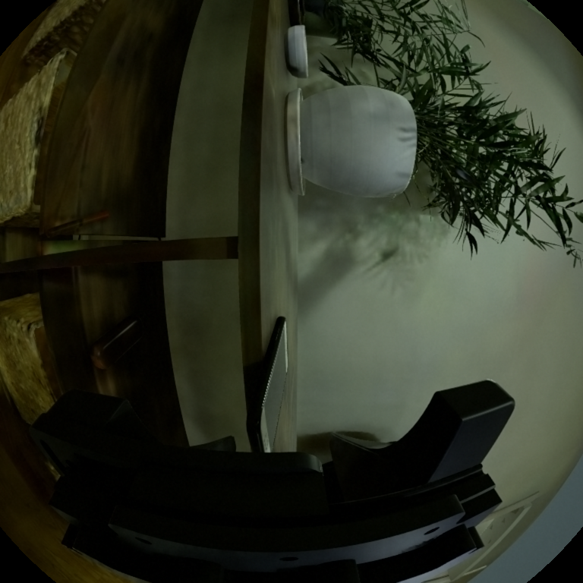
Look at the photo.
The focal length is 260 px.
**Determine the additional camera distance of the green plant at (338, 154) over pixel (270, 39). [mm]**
115 mm.

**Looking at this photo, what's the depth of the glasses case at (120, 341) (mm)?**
374 mm.

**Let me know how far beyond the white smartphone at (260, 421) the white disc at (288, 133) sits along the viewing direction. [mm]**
128 mm.

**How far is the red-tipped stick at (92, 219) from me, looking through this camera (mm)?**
301 mm.

